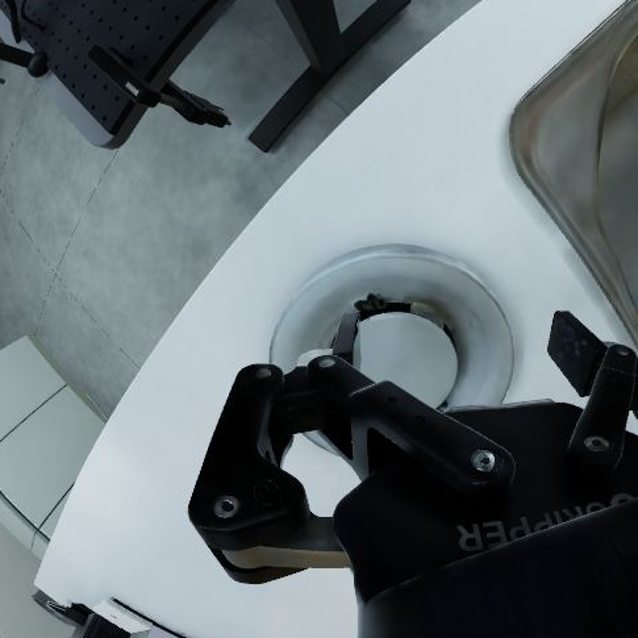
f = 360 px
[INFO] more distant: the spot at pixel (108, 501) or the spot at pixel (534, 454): The spot at pixel (108, 501).
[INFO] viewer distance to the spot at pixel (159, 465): 28.8 centimeters.
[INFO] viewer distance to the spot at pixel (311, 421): 11.0 centimeters.
